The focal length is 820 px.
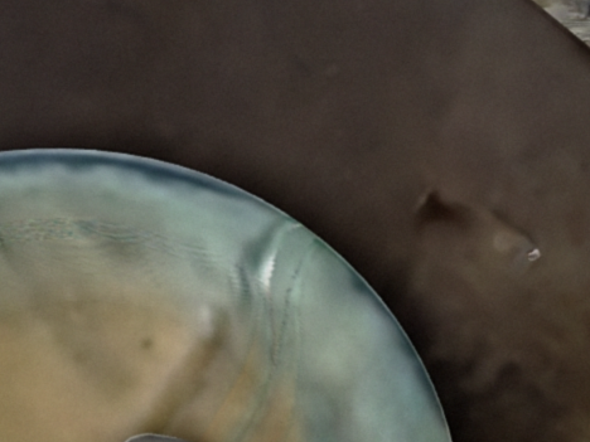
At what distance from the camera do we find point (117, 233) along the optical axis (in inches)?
4.74

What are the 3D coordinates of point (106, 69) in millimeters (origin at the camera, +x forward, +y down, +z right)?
(135, -24, -31)

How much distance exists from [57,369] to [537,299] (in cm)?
8.3

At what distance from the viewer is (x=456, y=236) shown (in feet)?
0.46

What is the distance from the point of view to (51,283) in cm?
13.2

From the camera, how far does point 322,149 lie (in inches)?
5.42

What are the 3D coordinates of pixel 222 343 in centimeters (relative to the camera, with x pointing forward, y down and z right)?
(13.6, 2.1, -1.2)

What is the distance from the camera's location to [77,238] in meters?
0.12

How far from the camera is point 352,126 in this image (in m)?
0.14

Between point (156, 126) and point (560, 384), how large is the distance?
83 mm

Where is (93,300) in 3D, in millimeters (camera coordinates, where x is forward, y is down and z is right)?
(135, 13, -34)

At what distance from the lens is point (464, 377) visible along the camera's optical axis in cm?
14.6

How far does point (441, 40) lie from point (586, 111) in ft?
0.09

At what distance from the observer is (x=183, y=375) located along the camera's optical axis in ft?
0.45

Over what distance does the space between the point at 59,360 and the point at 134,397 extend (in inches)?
0.56

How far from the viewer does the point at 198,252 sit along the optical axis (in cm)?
12.0
